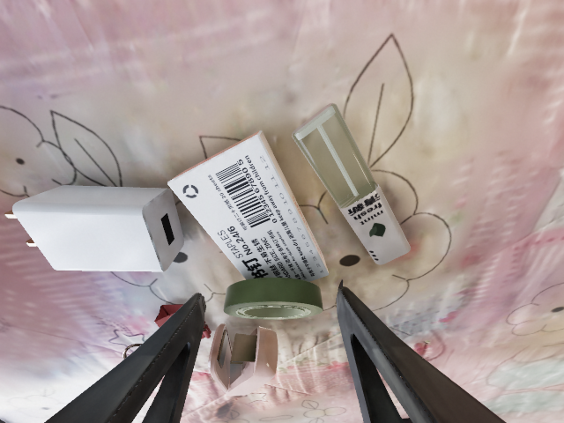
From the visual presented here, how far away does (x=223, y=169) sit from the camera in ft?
0.209

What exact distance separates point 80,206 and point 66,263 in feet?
0.093

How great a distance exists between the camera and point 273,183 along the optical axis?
66mm

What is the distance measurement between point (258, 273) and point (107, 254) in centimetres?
5.8

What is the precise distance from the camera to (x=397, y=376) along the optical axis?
2.03 inches

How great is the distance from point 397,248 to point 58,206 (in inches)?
5.19

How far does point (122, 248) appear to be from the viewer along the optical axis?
70 mm

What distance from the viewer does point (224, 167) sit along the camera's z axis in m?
0.063

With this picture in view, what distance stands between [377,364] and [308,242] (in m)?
0.045

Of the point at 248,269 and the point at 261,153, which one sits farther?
the point at 248,269

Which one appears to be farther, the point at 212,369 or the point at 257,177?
the point at 212,369

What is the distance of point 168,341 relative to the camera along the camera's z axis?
63mm

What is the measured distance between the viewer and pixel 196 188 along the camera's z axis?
2.62 inches

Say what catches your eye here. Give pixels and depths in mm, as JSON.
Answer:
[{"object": "phone charger", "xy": [112, 234], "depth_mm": 67}, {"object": "green tape roll", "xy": [254, 292], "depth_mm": 77}, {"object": "small rectangular container", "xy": [373, 227], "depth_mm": 82}, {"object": "pink stapler", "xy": [252, 356], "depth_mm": 114}]

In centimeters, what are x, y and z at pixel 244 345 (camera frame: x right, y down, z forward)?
(-2.3, 8.4, 11.9)

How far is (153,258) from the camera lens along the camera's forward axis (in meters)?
0.073

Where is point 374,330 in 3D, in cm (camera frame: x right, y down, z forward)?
(3.2, 4.1, 6.6)

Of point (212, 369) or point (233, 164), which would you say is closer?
point (233, 164)
